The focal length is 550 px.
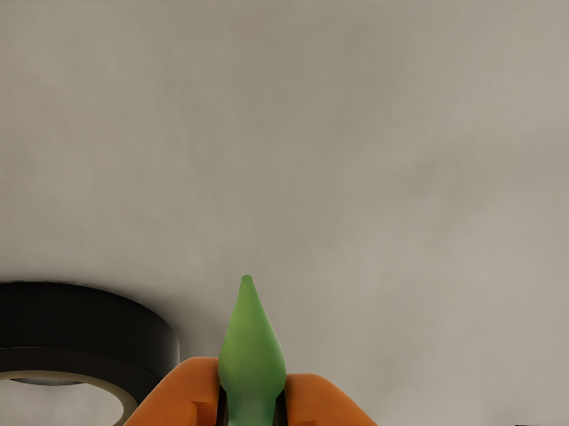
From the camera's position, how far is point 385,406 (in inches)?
7.78

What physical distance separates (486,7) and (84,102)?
6.3 centimetres

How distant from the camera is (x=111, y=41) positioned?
79 millimetres

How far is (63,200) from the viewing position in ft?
0.334

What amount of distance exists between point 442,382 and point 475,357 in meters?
0.019

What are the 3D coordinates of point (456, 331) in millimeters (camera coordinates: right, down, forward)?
(50, 35, 160)

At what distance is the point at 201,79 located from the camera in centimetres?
8.6

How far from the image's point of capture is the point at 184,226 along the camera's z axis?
4.39 inches

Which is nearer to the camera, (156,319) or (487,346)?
(156,319)

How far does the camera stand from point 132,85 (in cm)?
8.5

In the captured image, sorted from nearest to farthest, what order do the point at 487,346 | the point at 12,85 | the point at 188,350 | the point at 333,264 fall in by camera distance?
the point at 12,85
the point at 333,264
the point at 188,350
the point at 487,346

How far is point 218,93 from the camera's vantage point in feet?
0.290

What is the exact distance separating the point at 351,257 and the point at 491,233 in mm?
32

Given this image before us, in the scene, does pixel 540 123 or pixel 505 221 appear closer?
pixel 540 123

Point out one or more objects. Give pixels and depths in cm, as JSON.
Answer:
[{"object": "green writing instrument", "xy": [252, 404], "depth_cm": 6.2}]

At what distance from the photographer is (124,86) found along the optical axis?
0.280 feet

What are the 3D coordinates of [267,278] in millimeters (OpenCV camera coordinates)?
(-4, 15, 129)

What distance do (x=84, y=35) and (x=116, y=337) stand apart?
0.217ft
